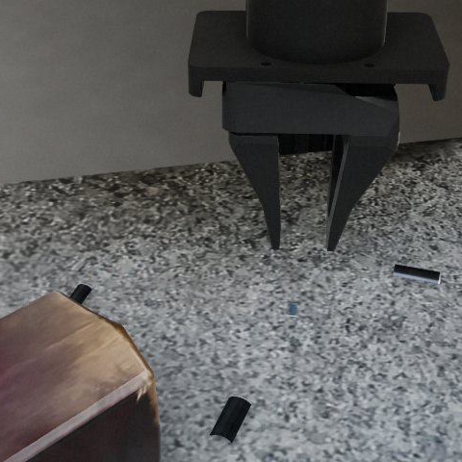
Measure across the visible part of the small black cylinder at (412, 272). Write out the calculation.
Physical size: about 2.4 cm
Edges: (393, 269), (440, 278)
Size in the image = sqrt((440 - 393)^2 + (278 - 269)^2) = 48 px
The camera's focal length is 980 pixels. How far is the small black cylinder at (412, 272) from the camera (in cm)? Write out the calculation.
Depth = focal length * physical size / size in the image = 980 * 2.4 / 48 = 49.0 cm
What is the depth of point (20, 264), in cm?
53.1
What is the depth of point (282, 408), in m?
0.449
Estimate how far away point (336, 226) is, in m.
0.437
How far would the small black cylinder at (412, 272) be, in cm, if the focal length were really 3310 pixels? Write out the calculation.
Depth = focal length * physical size / size in the image = 3310 * 2.4 / 48 = 165.5 cm
